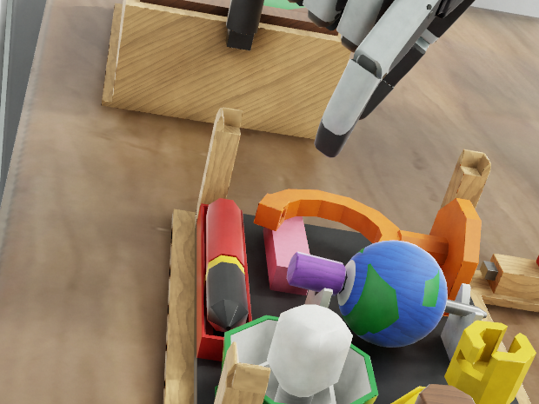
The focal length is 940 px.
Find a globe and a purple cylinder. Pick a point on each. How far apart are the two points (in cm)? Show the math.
Globe: at (389, 273), depth ≈ 39.6 cm
Purple cylinder: at (300, 264), depth ≈ 40.4 cm
Difference in the image plane ≈ 3.7 cm
Depth difference = 40.4 − 39.6 = 0.8 cm
Straight-line distance = √(difference in the image plane² + depth difference²) = √(3.7² + 0.8²) = 3.8 cm
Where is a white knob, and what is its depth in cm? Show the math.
Pixel: (302, 362)
Edges: (270, 346), (343, 366)
Apparent size = √((343 − 270)² + (366 − 346)²) = 76 px
Real size ≈ 2.8 cm
Distance from the camera = focal length × real size / apparent size = 940 × 2.8 / 76 = 34.6 cm
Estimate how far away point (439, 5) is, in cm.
42.2
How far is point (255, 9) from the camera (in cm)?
59.1
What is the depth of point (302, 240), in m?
0.47
